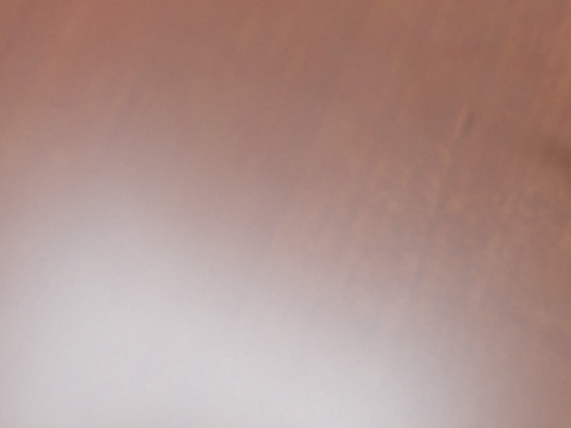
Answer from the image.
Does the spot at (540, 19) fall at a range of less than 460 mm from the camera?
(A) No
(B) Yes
B
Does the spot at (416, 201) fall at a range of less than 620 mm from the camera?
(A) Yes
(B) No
A
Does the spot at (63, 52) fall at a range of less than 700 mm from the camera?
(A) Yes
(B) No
A
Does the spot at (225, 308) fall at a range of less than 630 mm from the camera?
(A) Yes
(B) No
A
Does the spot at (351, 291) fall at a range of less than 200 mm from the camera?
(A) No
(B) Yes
A
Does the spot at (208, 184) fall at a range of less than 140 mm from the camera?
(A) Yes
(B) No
B
